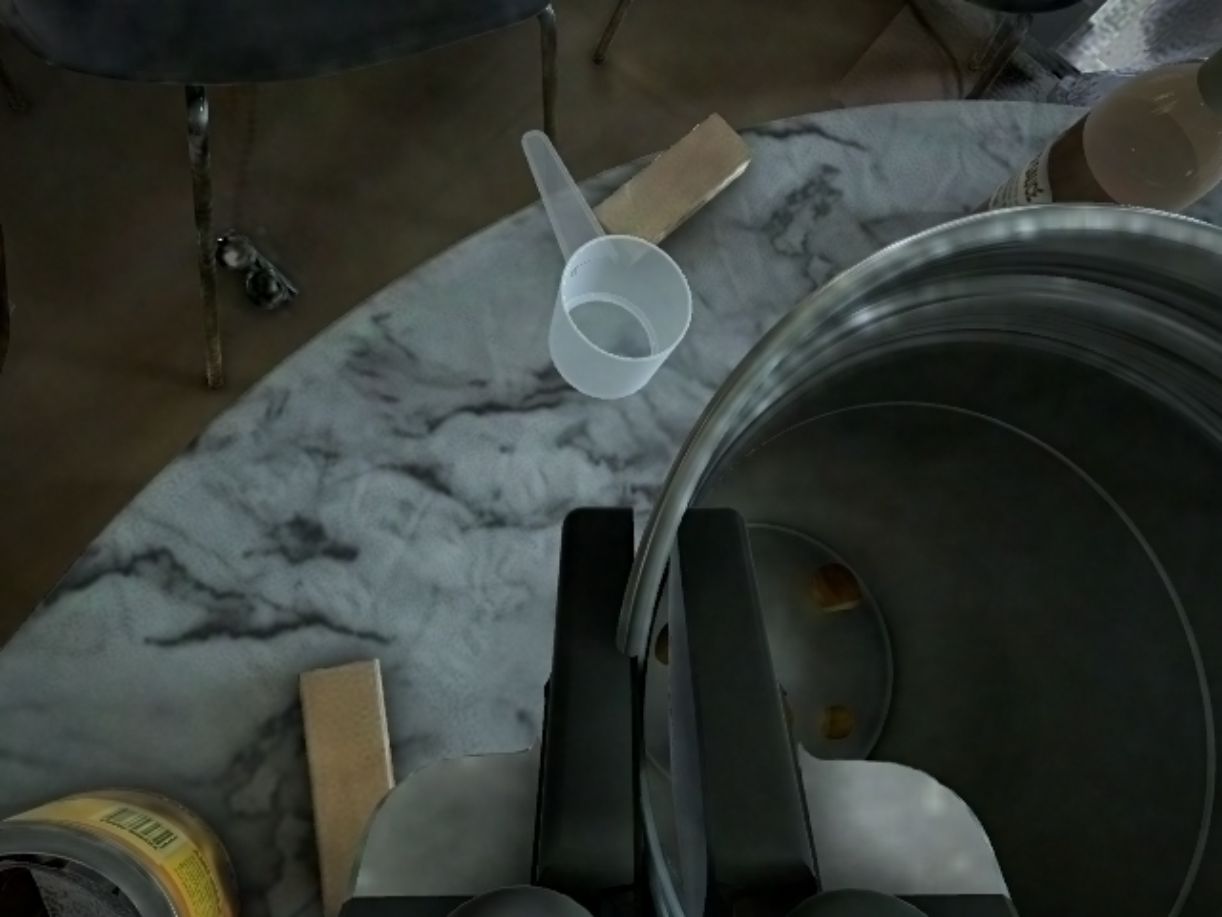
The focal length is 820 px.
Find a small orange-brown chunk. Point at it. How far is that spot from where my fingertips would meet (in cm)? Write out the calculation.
Where the fingertips would meet: pixel (653, 575), depth ≈ 8.7 cm
Small orange-brown chunk: pixel (833, 579), depth ≈ 18.5 cm
Forward = object depth - fingertip depth = 18.5 - 8.7 = 9.8 cm
Right of the fingertips ≈ 4.5 cm
Down from the fingertips ≈ 1.5 cm
Total distance = √(forward² + right² + down²) = √(9.8² + 4.5² + 1.5²) = 10.9 cm
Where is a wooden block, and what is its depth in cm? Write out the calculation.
Location: (644, 209)
Edge pixels: (653, 160), (694, 211)
Span in the image = √((694 - 653)² + (211 - 160)²) = 65 px
True span ≈ 2.6 cm
Depth = focal length · true span / span in the image = 820 · 2.6 / 65 = 32.8 cm
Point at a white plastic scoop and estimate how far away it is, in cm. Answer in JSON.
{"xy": [625, 333], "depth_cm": 33.3}
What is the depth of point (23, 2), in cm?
52.8
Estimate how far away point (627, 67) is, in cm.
124.6
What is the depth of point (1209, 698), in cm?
11.2
